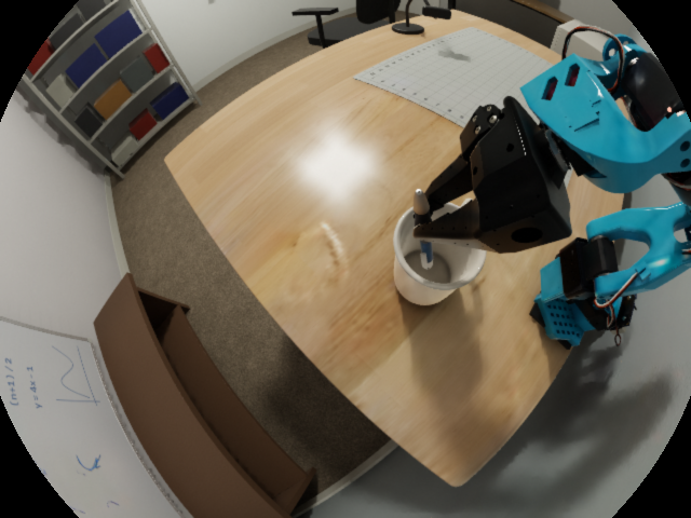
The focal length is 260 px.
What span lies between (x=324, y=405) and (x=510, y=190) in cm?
101.7

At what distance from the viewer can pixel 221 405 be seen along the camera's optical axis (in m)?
0.833

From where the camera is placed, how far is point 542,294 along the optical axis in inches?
8.70

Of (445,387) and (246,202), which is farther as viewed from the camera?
(246,202)

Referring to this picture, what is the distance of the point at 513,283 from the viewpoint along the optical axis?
0.262 m

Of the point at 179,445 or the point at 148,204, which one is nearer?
the point at 179,445

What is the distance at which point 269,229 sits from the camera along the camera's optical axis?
329 millimetres

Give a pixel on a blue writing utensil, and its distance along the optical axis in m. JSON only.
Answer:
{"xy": [422, 202], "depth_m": 0.138}

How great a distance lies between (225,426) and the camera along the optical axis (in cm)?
79.8

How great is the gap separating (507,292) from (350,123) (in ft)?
1.139

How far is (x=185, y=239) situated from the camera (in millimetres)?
1266

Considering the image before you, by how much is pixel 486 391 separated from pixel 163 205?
188.5 centimetres

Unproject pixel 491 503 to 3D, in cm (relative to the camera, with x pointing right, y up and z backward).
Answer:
(21.4, -35.7, -20.5)

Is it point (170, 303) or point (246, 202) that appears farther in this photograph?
point (170, 303)

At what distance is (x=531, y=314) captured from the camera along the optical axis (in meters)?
0.241

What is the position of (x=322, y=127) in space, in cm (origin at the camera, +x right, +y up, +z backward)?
(-3.9, 22.0, -39.0)

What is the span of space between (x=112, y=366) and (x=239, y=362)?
0.556m

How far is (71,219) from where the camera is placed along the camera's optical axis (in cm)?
89.4
